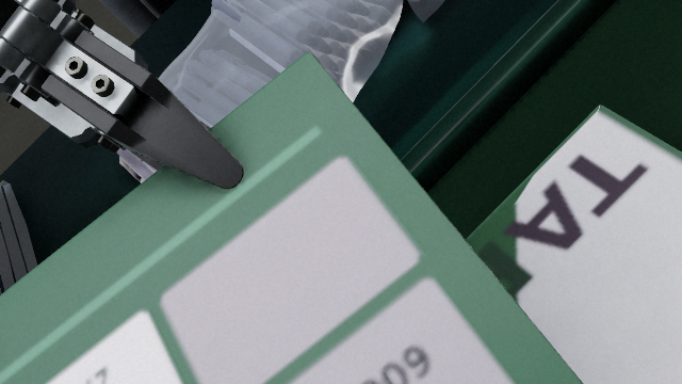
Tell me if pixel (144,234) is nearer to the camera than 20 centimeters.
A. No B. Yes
A.
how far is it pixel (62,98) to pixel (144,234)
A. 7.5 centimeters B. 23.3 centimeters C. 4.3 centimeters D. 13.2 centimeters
C.
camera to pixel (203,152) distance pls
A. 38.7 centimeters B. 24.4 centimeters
B.
